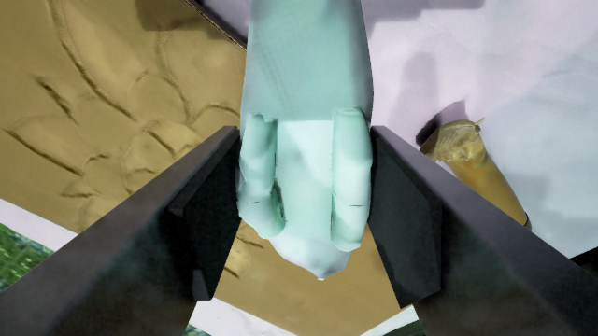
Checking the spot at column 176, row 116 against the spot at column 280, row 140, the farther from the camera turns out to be the spot at column 176, row 116.
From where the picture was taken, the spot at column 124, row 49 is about 4.1 in away.
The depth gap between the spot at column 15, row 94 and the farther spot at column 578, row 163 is 1.3 in.
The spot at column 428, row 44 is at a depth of 4.6 in.
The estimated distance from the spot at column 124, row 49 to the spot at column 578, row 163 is 11.0 in.
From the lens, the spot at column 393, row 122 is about 5.4 in away.
